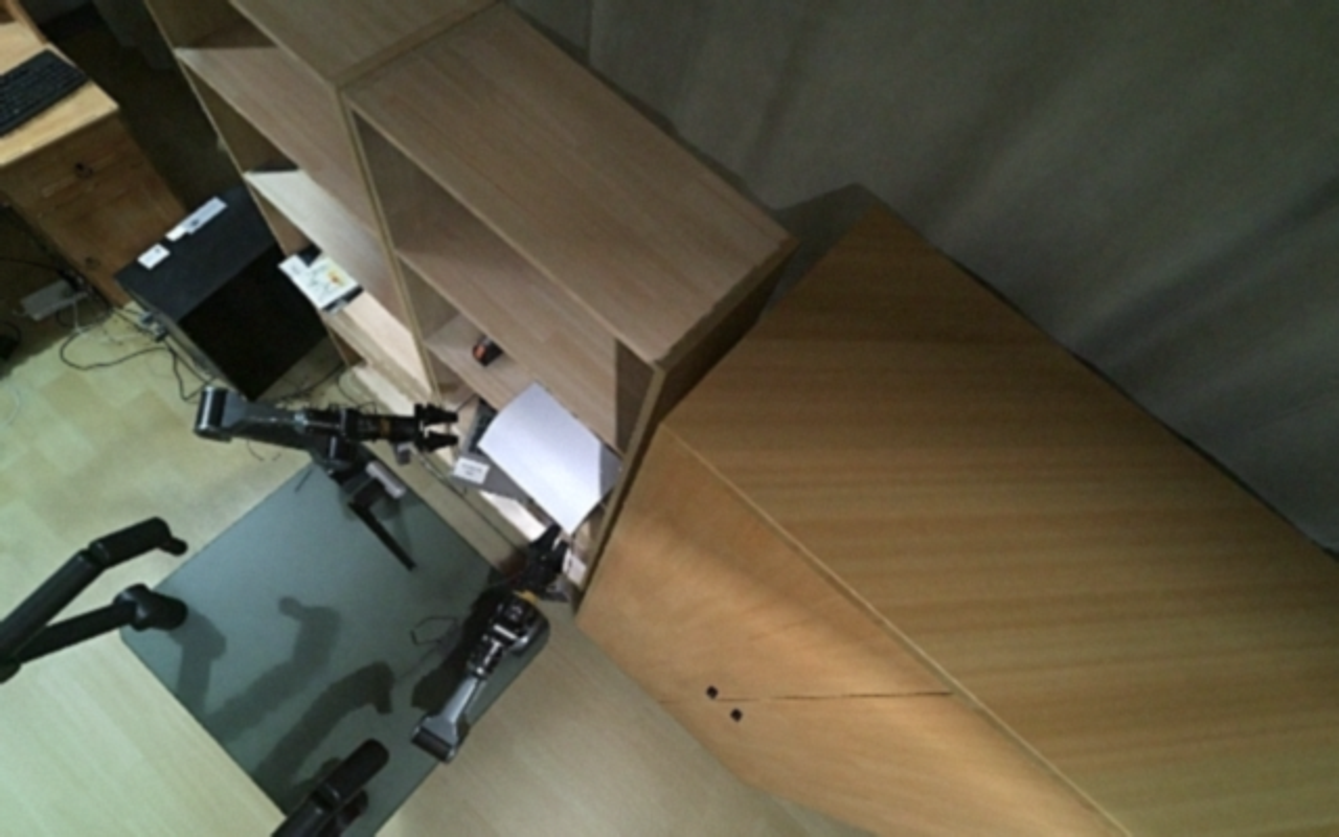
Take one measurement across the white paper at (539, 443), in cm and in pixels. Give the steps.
Real span ≈ 29.2 cm
Edge pixels: (504, 409), (598, 500)
Apparent span = sqrt((598 - 504)^2 + (500 - 409)^2) = 131 px
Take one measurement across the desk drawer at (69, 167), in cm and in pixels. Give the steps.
Real span ≈ 16.7 cm
Edge pixels: (58, 143), (82, 192)
Apparent span = sqrt((82 - 58)^2 + (192 - 143)^2) = 55 px
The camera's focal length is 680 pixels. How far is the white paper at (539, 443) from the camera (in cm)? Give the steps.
Distance = focal length * real span / apparent span = 680 * 29.2 / 131 = 151.6 cm
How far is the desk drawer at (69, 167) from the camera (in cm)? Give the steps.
Distance = focal length * real span / apparent span = 680 * 16.7 / 55 = 206.5 cm
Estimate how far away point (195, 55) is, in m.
1.321
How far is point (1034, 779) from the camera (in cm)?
68.8
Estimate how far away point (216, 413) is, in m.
1.378
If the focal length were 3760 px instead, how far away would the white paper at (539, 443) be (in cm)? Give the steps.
Distance = focal length * real span / apparent span = 3760 * 29.2 / 131 = 838.1 cm
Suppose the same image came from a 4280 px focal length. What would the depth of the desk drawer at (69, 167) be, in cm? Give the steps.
Distance = focal length * real span / apparent span = 4280 * 16.7 / 55 = 1299.6 cm
